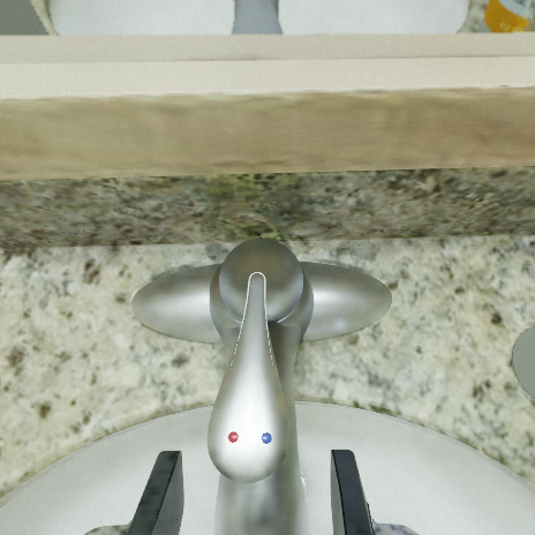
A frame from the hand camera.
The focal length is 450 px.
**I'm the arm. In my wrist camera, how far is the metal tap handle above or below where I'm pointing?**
Up: 15 mm.

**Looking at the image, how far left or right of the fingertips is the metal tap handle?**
Left: 5 mm.

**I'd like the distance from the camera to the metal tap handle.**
About 148 mm.

